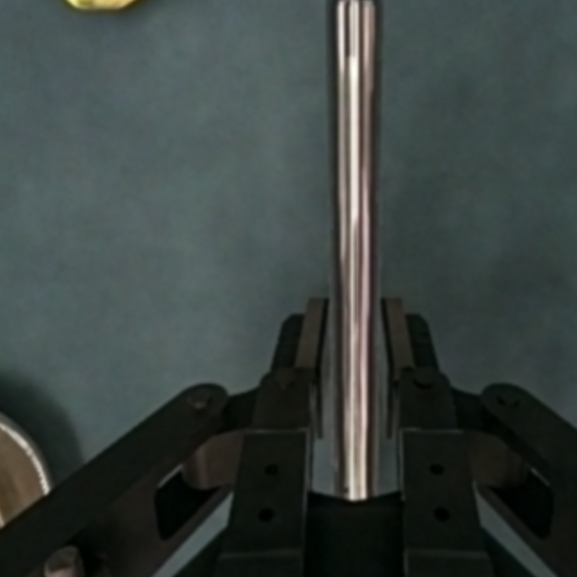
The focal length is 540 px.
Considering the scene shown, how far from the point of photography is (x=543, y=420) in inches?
4.52

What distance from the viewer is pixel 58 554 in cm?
10.0

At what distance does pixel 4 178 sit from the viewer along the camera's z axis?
19.1 centimetres

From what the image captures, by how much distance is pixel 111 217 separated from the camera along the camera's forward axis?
7.60 inches

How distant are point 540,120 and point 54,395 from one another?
20.6 cm

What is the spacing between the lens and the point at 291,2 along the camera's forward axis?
0.15m

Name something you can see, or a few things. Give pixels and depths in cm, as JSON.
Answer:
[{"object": "stick", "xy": [348, 122], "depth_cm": 13.1}]

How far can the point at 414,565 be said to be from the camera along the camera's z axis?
0.08 metres

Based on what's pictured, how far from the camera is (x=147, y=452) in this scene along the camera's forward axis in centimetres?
11.8

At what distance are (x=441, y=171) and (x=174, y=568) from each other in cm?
21.0

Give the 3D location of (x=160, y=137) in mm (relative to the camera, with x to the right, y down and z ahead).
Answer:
(-41, -51, 177)

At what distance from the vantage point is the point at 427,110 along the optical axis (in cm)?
16.3

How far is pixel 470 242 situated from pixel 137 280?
11.9 cm

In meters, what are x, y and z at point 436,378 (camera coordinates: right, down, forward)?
(0.036, 0.020, 0.129)
